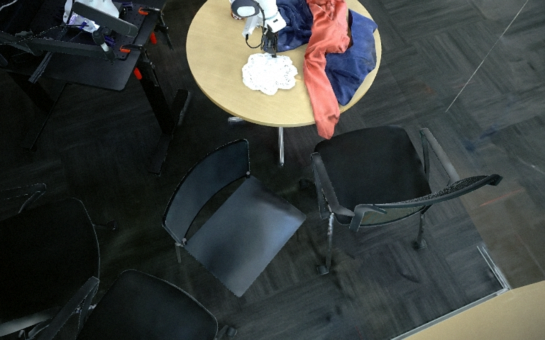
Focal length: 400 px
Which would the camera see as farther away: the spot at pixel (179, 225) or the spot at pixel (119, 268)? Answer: The spot at pixel (119, 268)
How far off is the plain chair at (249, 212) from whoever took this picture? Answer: 175 cm
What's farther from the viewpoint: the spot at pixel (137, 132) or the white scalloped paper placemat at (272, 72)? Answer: The spot at pixel (137, 132)
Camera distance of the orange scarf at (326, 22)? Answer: 179 cm
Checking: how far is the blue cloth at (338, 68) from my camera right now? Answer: 174 cm
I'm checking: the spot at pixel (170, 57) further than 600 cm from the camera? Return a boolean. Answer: False
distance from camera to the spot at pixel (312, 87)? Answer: 171 cm
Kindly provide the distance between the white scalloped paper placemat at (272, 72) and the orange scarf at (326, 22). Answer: 34 cm
